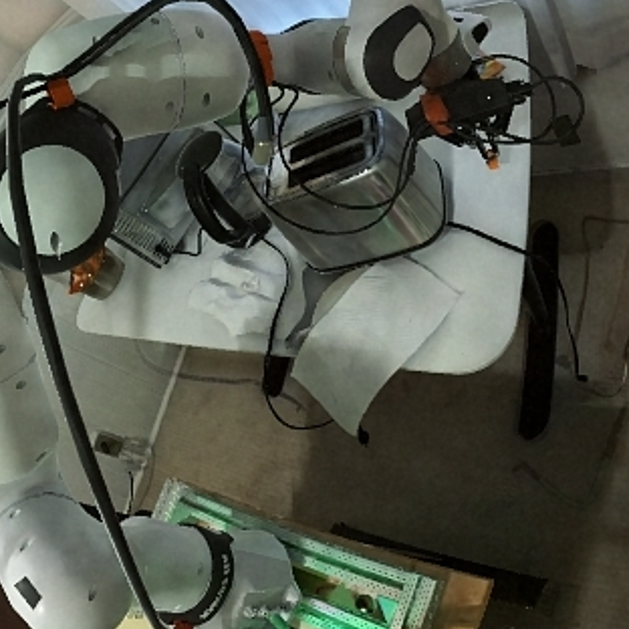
The spot at (202, 380) sits 207.3 centimeters from the camera.
Of the spot at (148, 208) and the white paper sheet seen at (402, 293), the one nearer the lens is the white paper sheet seen at (402, 293).
The crumpled white paper seen at (228, 269) and the white paper sheet seen at (402, 293) are 38.3 centimeters apart.
